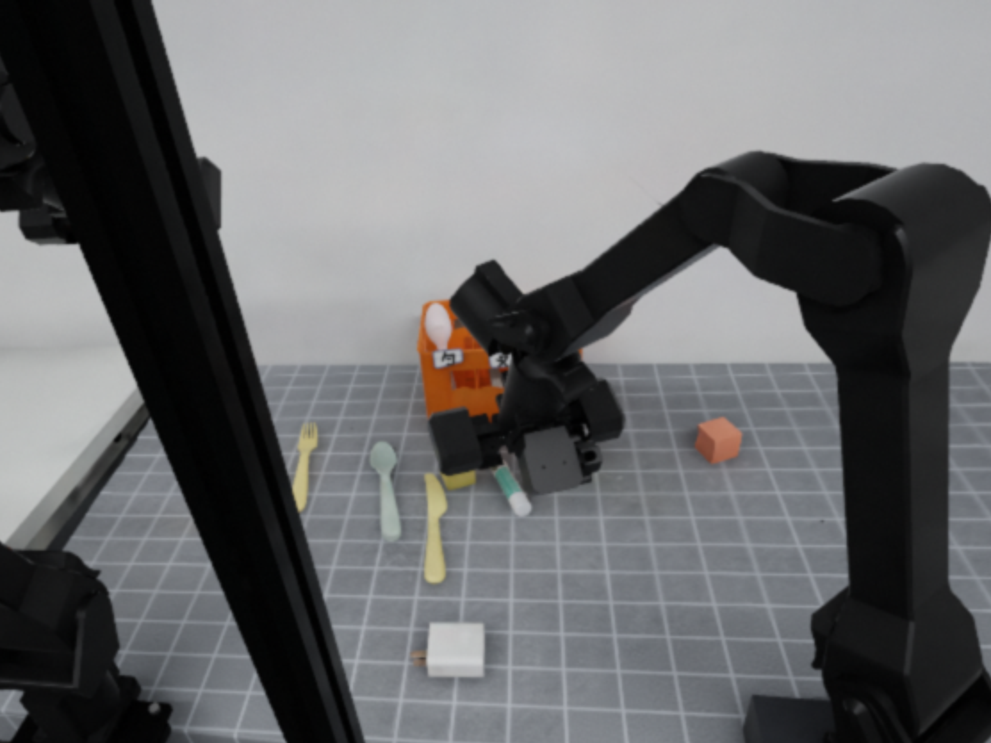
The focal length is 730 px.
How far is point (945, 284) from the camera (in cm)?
33.2
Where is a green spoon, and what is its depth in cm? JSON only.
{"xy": [389, 514], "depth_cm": 83.3}
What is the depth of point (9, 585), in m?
0.500
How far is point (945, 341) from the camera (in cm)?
35.3
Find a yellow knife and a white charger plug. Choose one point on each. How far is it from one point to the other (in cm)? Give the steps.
Yellow knife: pixel (435, 505), depth ≈ 84.0 cm
White charger plug: pixel (460, 658), depth ≈ 64.8 cm
Offset in the image plane ≈ 11.6 cm
Depth offset = 84.0 - 64.8 = 19.2 cm
Total distance = √(offset in the image plane² + depth offset²) = √(11.6² + 19.2²) = 22.4 cm
